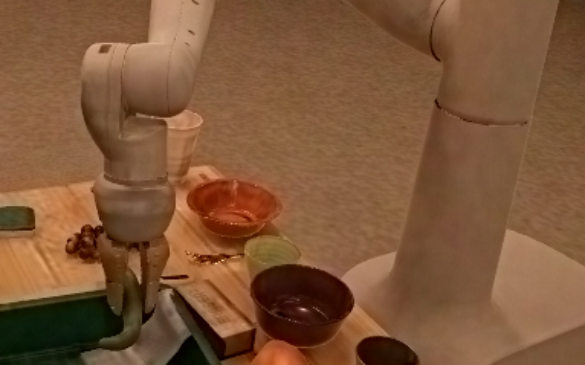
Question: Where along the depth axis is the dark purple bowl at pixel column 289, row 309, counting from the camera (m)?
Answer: 1.23 m.

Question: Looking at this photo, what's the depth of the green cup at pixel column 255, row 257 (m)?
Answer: 1.31 m.

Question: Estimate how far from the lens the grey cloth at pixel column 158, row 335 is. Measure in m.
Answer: 1.09 m.

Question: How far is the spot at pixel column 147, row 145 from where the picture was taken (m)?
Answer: 0.92 m.

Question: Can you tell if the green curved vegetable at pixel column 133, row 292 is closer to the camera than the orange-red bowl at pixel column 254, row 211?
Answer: Yep.

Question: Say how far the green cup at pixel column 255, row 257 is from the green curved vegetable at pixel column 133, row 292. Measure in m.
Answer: 0.33 m.

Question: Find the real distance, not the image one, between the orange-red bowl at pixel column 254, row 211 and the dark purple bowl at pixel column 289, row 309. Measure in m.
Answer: 0.29 m.

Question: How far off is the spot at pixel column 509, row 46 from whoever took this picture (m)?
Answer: 1.31 m.

